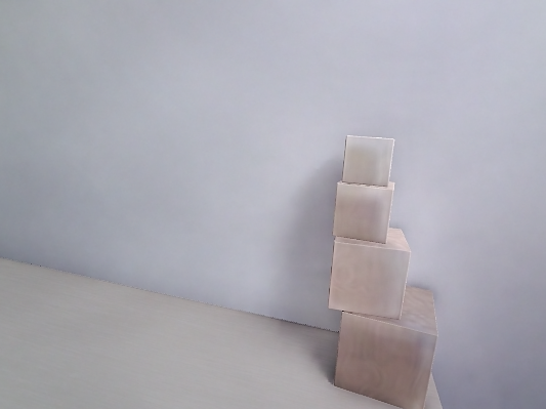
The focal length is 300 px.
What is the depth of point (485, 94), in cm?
27.9
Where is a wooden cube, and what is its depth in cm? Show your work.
Position in the image: (368, 278)
Edges: (332, 263), (407, 275)
Span in pixels = √((407 - 332)² + (275 - 263)²) = 76 px
True span ≈ 6.3 cm
Distance from the camera = focal length · true span / span in pixels = 300 · 6.3 / 76 = 24.9 cm
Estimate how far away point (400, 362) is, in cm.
26.0
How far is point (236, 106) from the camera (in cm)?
34.2
